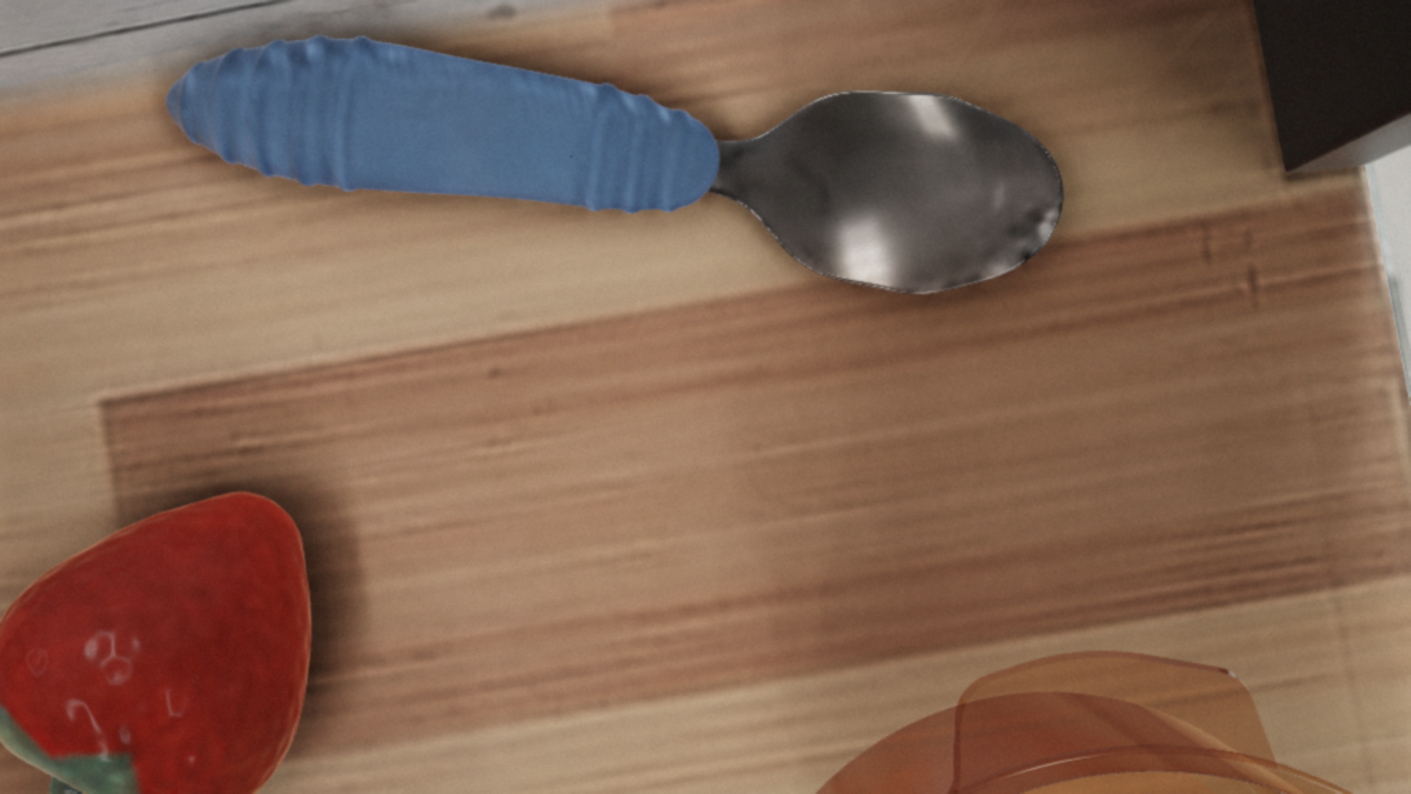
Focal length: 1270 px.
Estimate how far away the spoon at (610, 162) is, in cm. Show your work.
Physical size ≈ 13.5 cm
Endpoints: (172, 119), (1062, 207)
Apparent size = √((1062 - 172)² + (207 - 119)²) = 894 px
Distance from the camera = focal length · physical size / apparent size = 1270 · 13.5 / 894 = 19.2 cm
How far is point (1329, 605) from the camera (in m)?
0.198
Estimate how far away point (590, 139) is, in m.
0.185
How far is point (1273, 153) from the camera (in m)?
0.201
